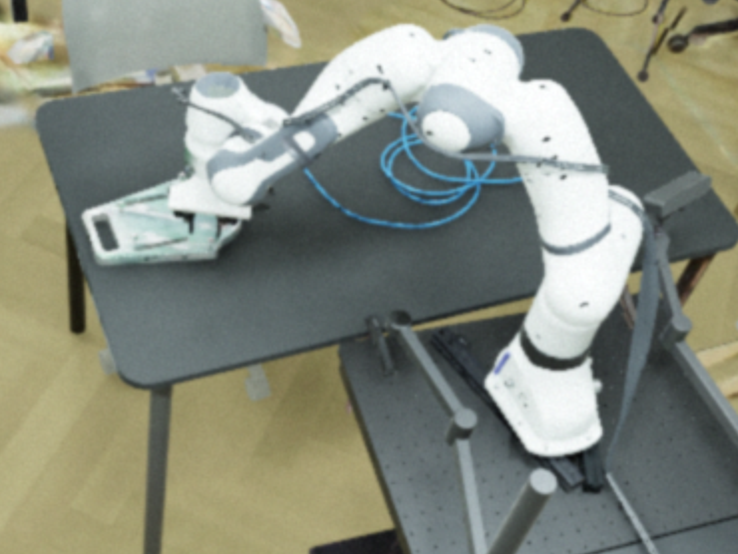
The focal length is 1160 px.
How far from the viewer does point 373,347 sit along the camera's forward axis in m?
2.031

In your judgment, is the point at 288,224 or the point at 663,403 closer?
the point at 663,403

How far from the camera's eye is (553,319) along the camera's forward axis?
1798mm

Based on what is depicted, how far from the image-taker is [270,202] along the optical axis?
2.227m

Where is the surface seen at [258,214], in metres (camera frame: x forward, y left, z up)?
(2.203, 0.209, 0.119)

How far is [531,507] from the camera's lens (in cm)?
142.3

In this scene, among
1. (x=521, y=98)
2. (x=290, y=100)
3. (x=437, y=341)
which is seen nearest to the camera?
(x=521, y=98)

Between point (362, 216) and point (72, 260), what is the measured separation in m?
0.756

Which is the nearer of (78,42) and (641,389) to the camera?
(641,389)

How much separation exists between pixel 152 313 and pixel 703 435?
0.985m

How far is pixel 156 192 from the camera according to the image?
7.107 feet

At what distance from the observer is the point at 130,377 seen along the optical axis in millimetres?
1934

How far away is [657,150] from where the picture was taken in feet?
8.251

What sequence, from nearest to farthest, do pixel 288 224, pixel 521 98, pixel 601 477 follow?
pixel 521 98
pixel 601 477
pixel 288 224

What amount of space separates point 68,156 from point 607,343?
1.067 meters

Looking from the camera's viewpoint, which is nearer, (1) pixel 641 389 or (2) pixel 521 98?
(2) pixel 521 98

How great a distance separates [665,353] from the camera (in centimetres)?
213.4

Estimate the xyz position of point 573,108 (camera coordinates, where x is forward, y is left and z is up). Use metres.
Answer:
(1.576, -0.278, 0.230)

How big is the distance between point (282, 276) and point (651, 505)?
75.9cm

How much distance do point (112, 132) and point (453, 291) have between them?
0.731m

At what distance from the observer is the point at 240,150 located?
69.05 inches

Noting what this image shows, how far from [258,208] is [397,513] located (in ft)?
1.769

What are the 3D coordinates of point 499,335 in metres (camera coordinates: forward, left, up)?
(2.095, -0.236, -0.106)
